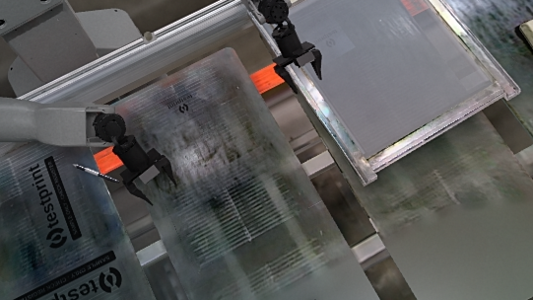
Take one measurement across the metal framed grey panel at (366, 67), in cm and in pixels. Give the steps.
Real size: about 47.4 cm
Endpoints: (309, 106), (453, 10)
Size in the image = sqrt((453 - 309)^2 + (106 - 10)^2) = 173 px
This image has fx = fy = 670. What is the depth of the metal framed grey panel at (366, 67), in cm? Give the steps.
Depth = focal length * real size / size in the image = 670 * 47.4 / 173 = 183.6 cm
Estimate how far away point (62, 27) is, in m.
1.790
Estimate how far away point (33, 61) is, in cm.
183.6
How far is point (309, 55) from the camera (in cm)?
160.0
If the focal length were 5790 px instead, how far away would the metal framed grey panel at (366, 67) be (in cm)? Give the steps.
Depth = focal length * real size / size in the image = 5790 * 47.4 / 173 = 1586.4 cm
